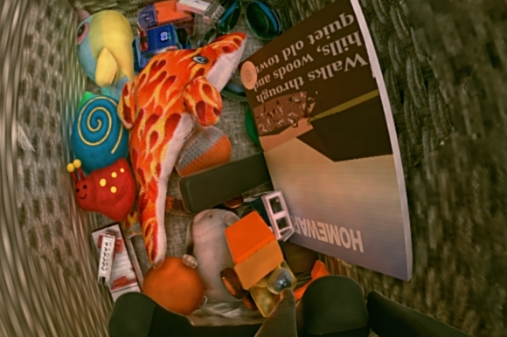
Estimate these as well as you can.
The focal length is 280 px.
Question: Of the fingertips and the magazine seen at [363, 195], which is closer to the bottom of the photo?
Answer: The fingertips.

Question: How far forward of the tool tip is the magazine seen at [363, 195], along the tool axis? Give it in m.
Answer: 0.121 m.

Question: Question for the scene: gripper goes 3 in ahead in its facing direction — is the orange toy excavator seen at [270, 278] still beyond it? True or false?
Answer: True.

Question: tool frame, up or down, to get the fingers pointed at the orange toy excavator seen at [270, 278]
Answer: Down.

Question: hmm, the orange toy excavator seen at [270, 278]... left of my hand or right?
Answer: Left.

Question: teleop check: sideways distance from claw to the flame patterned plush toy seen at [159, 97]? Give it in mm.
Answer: Left by 156 mm.

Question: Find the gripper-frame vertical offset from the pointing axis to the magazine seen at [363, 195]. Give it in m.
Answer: Up by 0.061 m.

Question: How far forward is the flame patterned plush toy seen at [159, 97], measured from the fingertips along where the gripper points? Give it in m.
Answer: 0.144 m.

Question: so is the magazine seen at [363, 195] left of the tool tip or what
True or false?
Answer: False.

